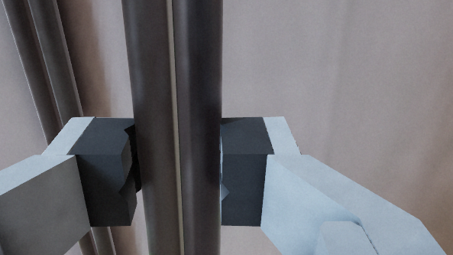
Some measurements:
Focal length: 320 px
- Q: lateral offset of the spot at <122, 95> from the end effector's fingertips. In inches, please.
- Should be 1.3 in to the left.
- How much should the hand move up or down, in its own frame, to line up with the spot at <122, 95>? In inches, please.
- The up/down offset of the spot at <122, 95> from the tool axis, in the gripper's own frame, is 0.7 in down.
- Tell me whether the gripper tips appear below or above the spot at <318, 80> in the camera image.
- In the camera image, the gripper tips are below the spot at <318, 80>.
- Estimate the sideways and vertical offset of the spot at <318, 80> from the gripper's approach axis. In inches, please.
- Move 2.3 in to the right and 0.5 in down.
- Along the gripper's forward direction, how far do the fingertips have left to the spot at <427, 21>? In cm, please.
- Looks like 7.3 cm.
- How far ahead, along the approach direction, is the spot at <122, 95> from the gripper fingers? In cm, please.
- The spot at <122, 95>: 6.8 cm.
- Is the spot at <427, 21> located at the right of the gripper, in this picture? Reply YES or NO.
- YES.
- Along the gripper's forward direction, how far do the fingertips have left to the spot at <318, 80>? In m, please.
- 0.071 m more.
